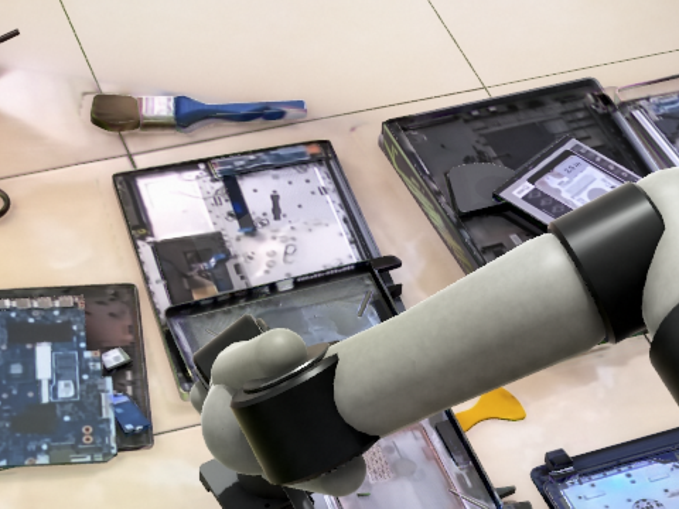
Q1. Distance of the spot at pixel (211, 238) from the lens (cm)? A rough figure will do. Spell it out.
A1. Two hundred thirty-eight centimetres

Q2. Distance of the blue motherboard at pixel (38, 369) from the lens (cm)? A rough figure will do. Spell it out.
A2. Two hundred twenty-two centimetres

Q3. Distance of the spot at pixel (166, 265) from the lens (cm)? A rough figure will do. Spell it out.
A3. Two hundred thirty-five centimetres

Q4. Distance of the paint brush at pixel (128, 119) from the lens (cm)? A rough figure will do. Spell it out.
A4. Two hundred fifty-two centimetres

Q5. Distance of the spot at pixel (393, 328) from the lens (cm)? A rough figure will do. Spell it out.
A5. One hundred fifty-two centimetres

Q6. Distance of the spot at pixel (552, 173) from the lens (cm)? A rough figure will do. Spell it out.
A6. Two hundred forty-two centimetres

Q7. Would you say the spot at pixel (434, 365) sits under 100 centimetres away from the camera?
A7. No

